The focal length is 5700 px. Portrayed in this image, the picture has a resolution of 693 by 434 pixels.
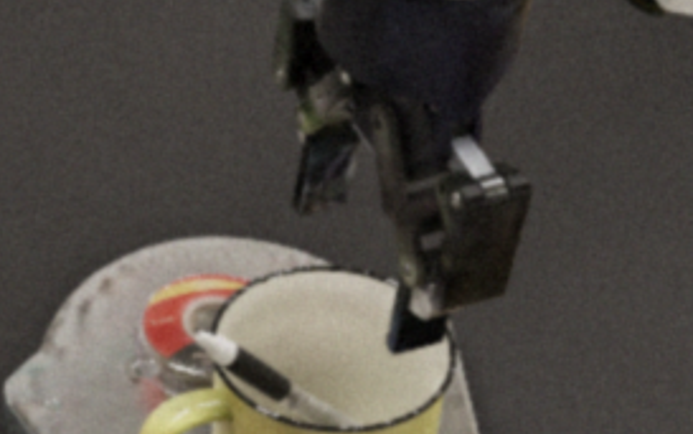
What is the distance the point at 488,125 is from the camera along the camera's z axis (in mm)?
2489

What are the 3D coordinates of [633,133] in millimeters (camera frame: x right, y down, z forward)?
(126, -37, 2493)

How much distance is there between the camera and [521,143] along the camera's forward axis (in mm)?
2482

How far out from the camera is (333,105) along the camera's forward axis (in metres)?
2.079

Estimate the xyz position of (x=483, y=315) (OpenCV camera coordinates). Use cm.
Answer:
(5.8, 4.2, 239.4)

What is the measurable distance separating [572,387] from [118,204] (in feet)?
0.708

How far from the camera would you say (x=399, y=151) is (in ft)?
6.717

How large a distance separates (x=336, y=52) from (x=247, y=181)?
430 mm

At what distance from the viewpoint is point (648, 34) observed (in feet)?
8.357

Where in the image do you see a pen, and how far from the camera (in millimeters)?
[323,414], 2228 millimeters

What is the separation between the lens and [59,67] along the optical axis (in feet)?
8.190

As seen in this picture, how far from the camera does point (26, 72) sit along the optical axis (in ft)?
8.175

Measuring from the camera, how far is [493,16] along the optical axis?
1.998 m

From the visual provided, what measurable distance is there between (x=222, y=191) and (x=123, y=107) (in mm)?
68
